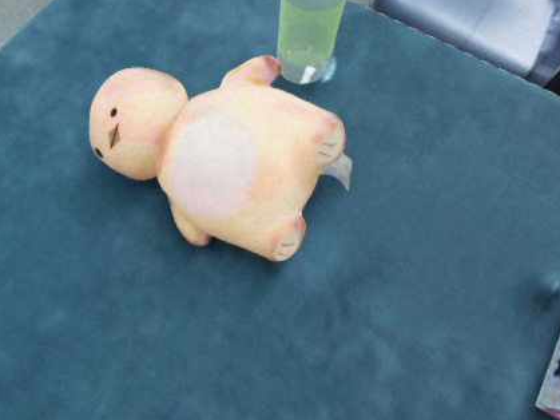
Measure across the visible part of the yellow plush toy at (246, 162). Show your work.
True span: about 16.9 cm
Endpoints: (145, 68), (301, 214)
Apparent span = sqrt((301 - 145)^2 + (214 - 68)^2) = 214 px
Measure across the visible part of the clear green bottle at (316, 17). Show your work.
True span: about 5.2 cm
Endpoints: (279, 15), (340, 19)
Apparent span = sqrt((340 - 279)^2 + (19 - 15)^2) = 61 px
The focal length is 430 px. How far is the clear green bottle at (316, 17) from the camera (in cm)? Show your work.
Distance from the camera = focal length * true span / apparent span = 430 * 5.2 / 61 = 36.7 cm
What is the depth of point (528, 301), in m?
0.351
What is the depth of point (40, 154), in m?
0.431
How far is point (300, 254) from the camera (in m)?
0.377
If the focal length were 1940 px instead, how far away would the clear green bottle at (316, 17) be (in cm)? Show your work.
Distance from the camera = focal length * true span / apparent span = 1940 * 5.2 / 61 = 165.4 cm
